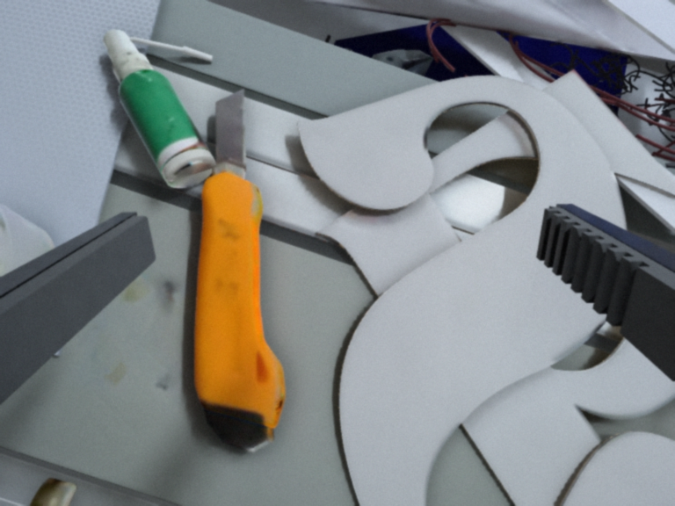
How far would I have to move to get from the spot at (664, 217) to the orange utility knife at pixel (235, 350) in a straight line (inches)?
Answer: approx 9.9 inches
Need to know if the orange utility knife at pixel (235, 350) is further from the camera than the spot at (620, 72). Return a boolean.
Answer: false
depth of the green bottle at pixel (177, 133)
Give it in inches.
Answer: Estimated at 8.8 inches.
